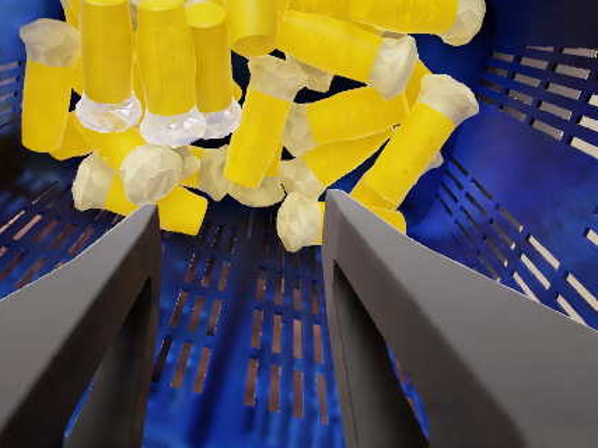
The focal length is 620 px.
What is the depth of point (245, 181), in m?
0.263
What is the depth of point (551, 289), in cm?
20.1
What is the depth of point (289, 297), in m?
0.244
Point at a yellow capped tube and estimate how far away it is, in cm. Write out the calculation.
Pixel: (405, 167)
Edges: (368, 187), (461, 82)
Apparent size = sqrt((461 - 368)^2 + (187 - 82)^2) = 140 px
True size ≈ 5.5 cm
Distance from the camera = focal length * true size / apparent size = 620 * 5.5 / 140 = 24.4 cm
